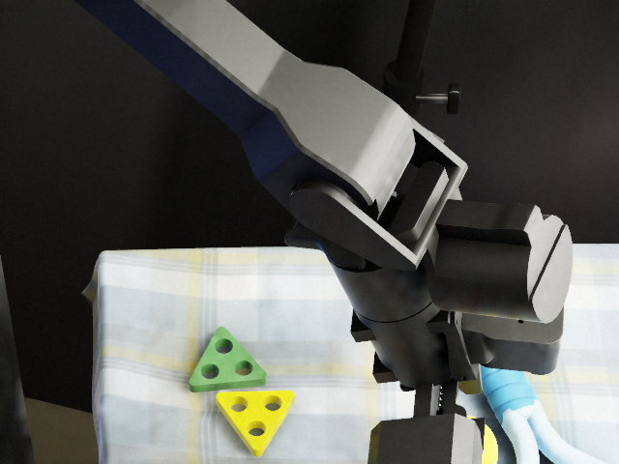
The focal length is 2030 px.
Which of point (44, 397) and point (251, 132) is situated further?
point (44, 397)

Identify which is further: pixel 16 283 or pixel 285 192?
pixel 16 283

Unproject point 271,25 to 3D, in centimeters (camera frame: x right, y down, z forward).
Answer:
(-3.2, -17.4, 170.6)

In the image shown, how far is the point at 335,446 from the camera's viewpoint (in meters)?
1.29

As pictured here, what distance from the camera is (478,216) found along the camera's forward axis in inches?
41.72

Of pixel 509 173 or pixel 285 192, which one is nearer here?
pixel 285 192

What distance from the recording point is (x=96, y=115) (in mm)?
1825

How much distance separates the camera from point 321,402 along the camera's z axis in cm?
131.6

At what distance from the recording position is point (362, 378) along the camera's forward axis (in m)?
1.33

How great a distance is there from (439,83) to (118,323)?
0.53 m

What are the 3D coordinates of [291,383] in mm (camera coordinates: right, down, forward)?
(-12, 99, 1324)

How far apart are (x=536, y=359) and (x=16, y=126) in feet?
2.74

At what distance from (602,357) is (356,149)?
366mm

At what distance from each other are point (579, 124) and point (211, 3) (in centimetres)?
84.7

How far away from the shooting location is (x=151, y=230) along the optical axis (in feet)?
6.33

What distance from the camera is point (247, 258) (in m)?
1.39

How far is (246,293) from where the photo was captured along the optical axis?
1369 mm
